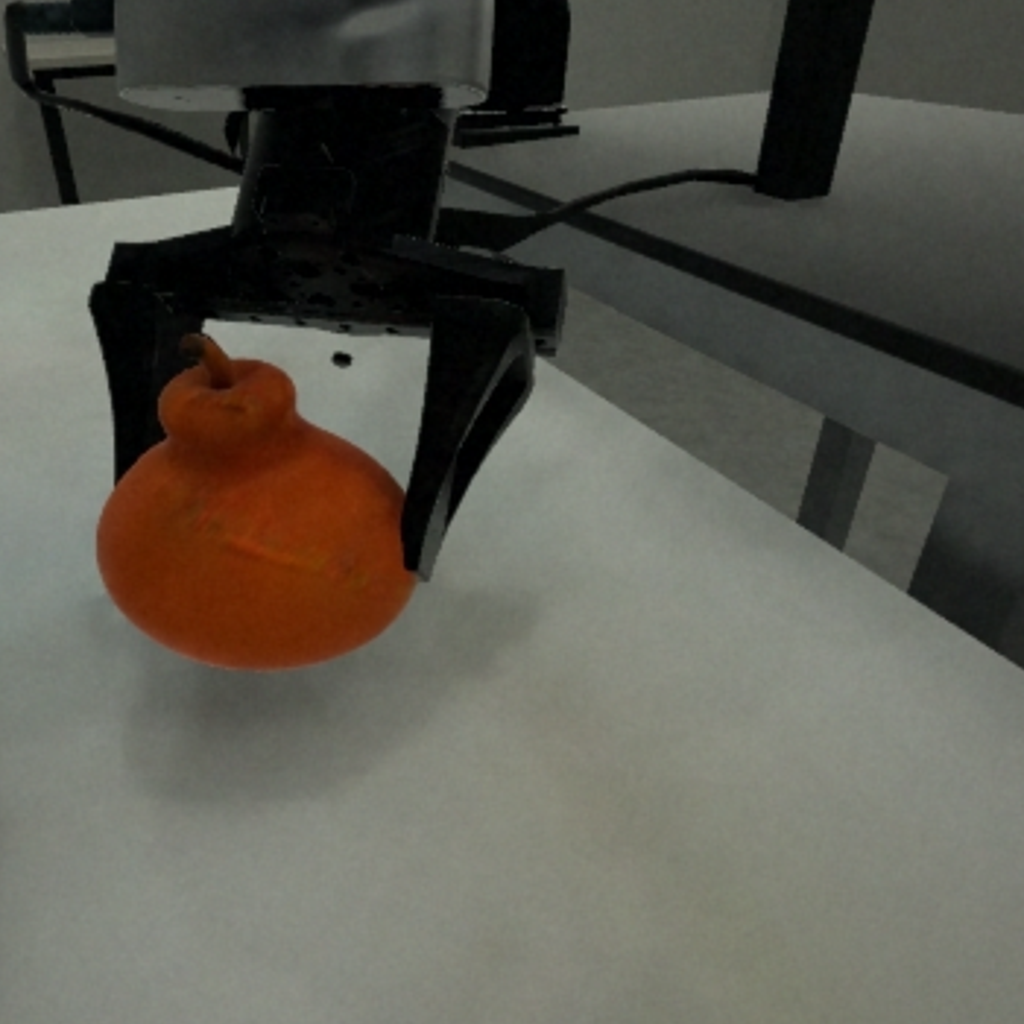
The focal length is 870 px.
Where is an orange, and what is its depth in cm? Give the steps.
Pixel: (217, 519)
Endpoints: (132, 465), (412, 595)
Apparent span = sqrt((412 - 132)^2 + (595 - 465)^2) = 309 px
Actual span: about 8.2 cm
Distance from the camera = focal length * actual span / apparent span = 870 * 8.2 / 309 = 23.1 cm
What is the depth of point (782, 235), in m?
0.426
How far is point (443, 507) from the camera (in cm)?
25.1
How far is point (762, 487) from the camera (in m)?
1.822
